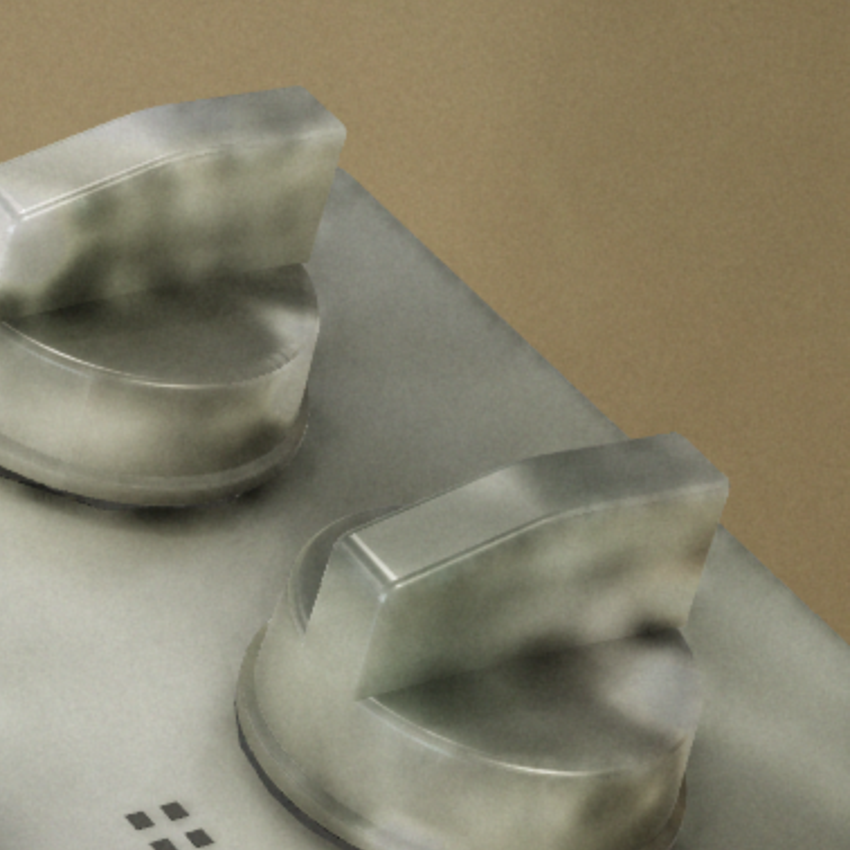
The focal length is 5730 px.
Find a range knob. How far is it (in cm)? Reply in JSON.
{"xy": [149, 300], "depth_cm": 70.9}
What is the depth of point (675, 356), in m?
2.057
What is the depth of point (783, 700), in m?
0.701
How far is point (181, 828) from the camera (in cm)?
65.5
